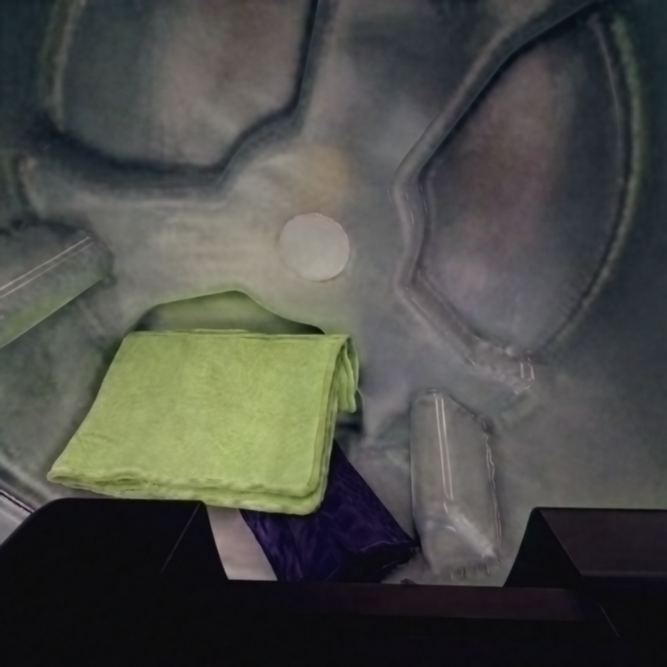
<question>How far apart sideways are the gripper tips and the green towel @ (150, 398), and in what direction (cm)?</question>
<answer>8.4 centimetres left</answer>
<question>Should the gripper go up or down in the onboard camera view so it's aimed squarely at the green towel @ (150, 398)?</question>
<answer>up</answer>
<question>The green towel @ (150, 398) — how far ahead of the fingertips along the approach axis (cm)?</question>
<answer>roughly 4.7 centimetres</answer>
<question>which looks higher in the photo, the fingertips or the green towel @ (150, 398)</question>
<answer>the green towel @ (150, 398)</answer>
